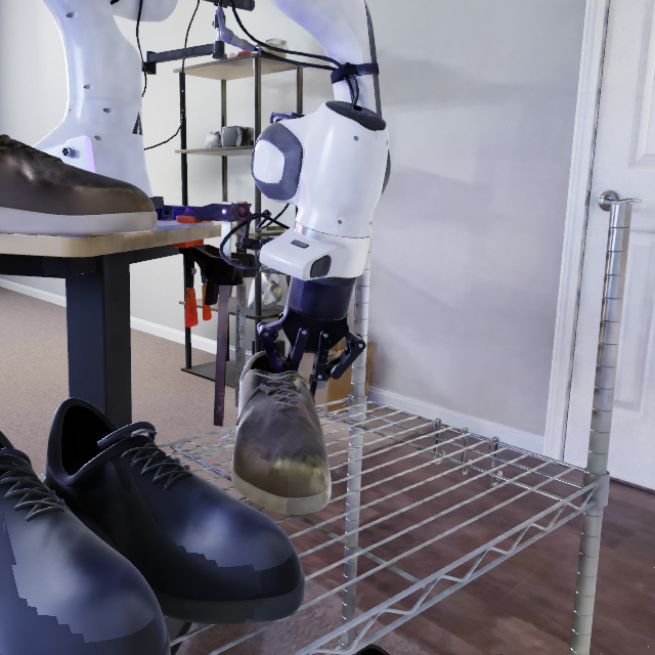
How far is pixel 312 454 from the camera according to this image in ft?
2.138

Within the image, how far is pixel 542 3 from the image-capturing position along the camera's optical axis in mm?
2197

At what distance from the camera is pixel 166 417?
8.825 ft

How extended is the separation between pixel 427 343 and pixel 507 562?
3.744 feet

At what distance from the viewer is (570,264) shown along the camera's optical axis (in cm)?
222.2

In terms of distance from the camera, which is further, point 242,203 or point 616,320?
point 242,203

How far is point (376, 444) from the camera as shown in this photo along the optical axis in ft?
8.049

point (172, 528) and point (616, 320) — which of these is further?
point (616, 320)

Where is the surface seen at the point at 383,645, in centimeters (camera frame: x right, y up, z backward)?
(11.3, -64.6, -135.4)

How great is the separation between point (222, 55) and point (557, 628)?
4.870 ft

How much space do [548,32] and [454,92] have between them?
15.34 inches

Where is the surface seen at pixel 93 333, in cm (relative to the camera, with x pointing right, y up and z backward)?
(-31.7, -0.8, -90.3)

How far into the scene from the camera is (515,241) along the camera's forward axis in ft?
7.770

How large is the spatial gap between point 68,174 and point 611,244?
23.54 inches

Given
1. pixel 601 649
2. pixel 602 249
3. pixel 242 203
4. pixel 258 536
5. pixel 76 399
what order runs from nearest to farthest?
pixel 258 536 < pixel 76 399 < pixel 242 203 < pixel 601 649 < pixel 602 249

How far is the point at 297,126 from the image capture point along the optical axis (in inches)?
29.23

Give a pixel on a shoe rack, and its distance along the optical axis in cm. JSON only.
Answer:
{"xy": [610, 322], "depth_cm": 72.5}

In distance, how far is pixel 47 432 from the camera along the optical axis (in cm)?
248.3
